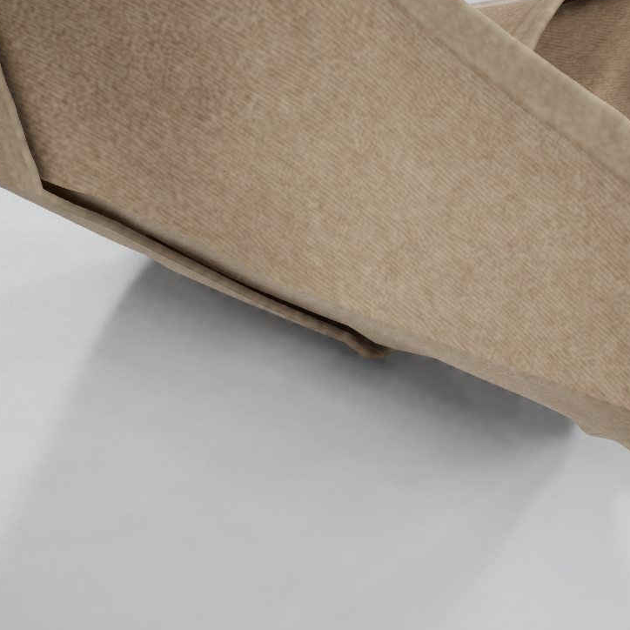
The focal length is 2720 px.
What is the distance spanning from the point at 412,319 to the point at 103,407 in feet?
0.53

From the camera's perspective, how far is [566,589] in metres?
0.93

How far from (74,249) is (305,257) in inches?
7.60

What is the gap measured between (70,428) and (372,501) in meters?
0.11

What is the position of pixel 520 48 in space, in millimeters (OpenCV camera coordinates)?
(58, -75, 765)

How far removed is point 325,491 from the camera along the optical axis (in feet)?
3.08

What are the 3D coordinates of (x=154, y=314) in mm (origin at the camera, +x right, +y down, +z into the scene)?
(-58, 0, 986)

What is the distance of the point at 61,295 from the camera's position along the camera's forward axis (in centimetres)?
98.4

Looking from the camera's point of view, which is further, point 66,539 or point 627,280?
point 66,539

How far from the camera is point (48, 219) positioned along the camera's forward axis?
1.01 m

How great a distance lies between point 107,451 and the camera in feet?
3.07

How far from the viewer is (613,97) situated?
1085 millimetres

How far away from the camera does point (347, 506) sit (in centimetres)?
93.7

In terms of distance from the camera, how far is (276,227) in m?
0.83

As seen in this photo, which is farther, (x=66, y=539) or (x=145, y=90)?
(x=66, y=539)

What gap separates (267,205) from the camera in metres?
0.83

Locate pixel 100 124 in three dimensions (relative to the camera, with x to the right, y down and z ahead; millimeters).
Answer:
(-66, -59, 841)

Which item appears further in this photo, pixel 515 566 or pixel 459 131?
pixel 515 566

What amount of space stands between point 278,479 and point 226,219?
5.30 inches

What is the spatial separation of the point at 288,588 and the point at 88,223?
5.45 inches

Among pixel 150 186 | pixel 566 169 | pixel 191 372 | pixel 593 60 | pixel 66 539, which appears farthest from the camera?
pixel 593 60

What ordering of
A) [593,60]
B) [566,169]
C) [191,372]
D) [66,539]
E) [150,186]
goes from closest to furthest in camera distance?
1. [566,169]
2. [150,186]
3. [66,539]
4. [191,372]
5. [593,60]

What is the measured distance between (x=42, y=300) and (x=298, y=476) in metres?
0.12
